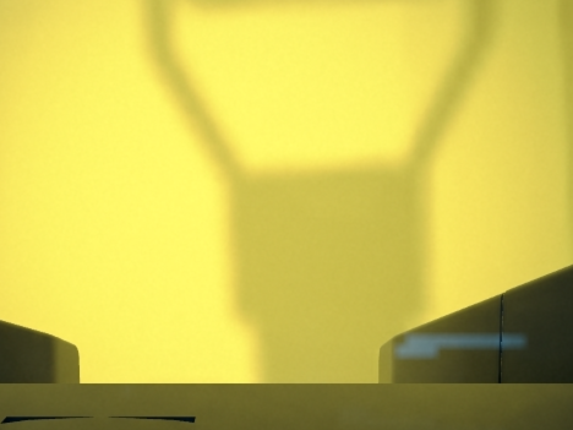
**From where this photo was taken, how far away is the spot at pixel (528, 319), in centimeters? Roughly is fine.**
Around 8 centimeters.

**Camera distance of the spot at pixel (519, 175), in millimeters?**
Around 258 millimeters.

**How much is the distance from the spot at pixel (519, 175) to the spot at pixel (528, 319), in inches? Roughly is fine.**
Around 7 inches.

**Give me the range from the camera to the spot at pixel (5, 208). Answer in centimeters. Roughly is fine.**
Around 28 centimeters.

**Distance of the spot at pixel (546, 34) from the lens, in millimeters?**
Around 250 millimeters.

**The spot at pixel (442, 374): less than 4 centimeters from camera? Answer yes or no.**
No.

